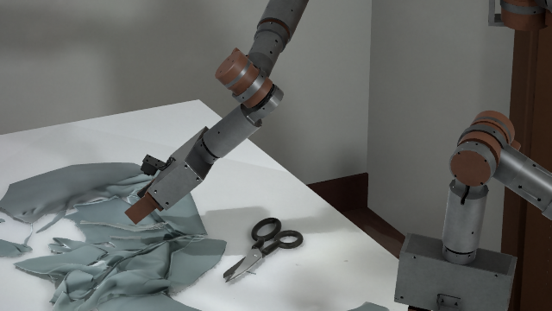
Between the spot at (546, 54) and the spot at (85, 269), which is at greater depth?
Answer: the spot at (546, 54)
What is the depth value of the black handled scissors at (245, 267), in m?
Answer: 3.02 metres
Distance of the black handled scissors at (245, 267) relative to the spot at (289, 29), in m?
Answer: 0.38 metres
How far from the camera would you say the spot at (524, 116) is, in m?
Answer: 4.41 metres
